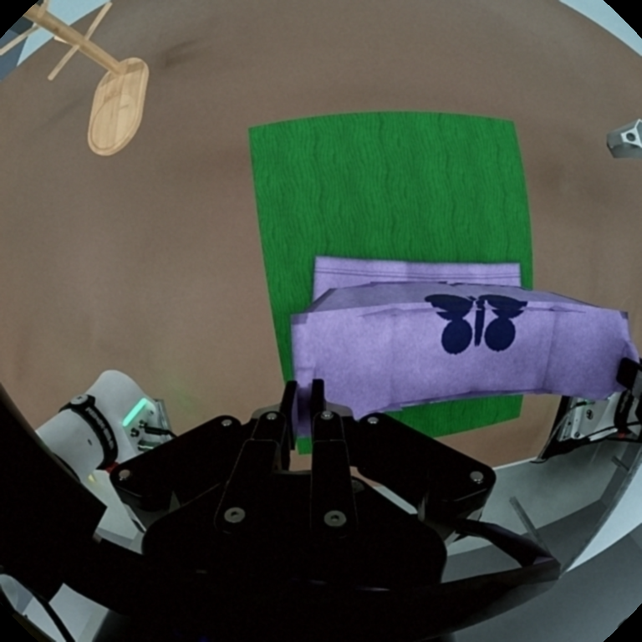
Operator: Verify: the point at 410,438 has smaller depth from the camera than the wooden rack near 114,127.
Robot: yes
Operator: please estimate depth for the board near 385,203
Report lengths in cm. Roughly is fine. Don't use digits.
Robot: thirty-two centimetres
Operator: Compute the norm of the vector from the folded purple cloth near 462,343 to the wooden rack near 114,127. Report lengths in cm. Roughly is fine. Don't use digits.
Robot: sixty-four centimetres
